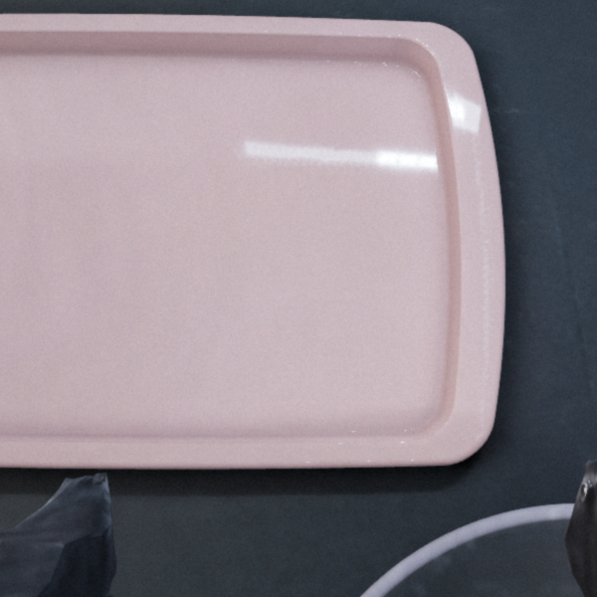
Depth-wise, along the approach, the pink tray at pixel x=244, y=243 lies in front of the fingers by 0.186 m.
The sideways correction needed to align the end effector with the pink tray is 0.024 m to the left.
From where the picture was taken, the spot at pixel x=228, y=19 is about 0.334 m away.
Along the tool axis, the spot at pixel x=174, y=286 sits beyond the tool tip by 0.175 m.
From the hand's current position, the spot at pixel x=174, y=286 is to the left.
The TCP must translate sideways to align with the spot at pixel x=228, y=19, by 0.030 m to the left.
